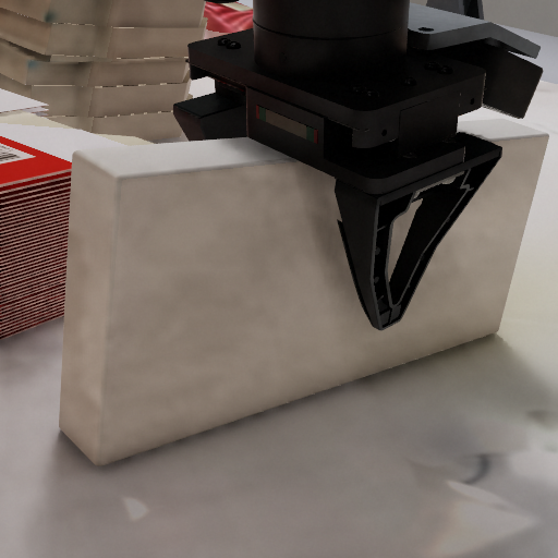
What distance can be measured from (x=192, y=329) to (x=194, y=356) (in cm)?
1.2

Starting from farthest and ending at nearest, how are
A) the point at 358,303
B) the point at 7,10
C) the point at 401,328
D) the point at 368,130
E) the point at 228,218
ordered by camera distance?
the point at 7,10 > the point at 401,328 > the point at 358,303 > the point at 228,218 > the point at 368,130

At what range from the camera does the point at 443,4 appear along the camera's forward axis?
0.38 meters

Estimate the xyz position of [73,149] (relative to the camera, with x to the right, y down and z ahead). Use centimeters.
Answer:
(-9.8, -6.1, 41.5)

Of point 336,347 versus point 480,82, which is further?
point 336,347

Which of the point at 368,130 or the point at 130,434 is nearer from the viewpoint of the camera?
the point at 368,130

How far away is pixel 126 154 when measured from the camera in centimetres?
29.1

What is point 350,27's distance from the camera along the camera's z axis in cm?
29.7

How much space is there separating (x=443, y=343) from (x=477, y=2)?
6.34 inches

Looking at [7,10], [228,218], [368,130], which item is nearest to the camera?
[368,130]

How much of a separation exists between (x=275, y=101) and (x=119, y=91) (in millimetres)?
394

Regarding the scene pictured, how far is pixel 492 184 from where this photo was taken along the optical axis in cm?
40.7

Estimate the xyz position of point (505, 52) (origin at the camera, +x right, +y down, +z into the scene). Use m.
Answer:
(0.090, -0.090, 0.349)

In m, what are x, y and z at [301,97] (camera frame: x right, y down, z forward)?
(0.008, -0.062, 0.300)

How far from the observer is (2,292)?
37.6 cm

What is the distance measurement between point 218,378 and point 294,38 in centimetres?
12.9

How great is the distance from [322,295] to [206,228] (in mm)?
74

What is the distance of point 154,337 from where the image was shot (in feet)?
1.00

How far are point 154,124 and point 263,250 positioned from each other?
41.6cm

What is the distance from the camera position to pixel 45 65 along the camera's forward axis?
0.64 meters

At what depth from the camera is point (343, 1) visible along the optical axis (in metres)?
0.29

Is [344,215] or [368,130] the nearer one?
[368,130]

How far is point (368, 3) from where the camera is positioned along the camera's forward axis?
0.29 metres
